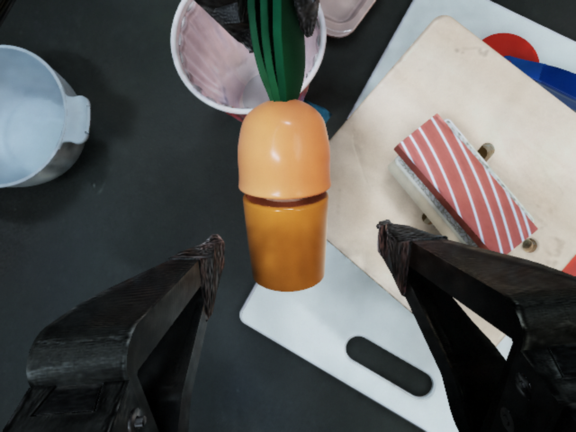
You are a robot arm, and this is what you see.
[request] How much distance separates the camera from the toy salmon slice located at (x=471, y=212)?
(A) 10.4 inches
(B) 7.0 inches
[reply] (B)
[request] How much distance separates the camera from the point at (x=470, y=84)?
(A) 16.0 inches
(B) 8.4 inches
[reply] (B)
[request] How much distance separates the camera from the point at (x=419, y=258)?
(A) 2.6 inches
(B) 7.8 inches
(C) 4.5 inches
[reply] (C)
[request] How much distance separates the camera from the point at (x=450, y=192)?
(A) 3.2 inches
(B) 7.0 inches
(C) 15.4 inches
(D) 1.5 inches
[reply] (B)
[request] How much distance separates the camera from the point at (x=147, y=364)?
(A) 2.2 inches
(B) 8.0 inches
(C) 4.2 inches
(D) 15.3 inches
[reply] (C)
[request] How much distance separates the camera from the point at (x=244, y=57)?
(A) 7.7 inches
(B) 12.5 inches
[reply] (B)
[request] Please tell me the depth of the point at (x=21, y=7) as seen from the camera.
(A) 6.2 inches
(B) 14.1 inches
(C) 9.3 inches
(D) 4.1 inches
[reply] (B)
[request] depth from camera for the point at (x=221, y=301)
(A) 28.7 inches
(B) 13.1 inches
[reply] (B)
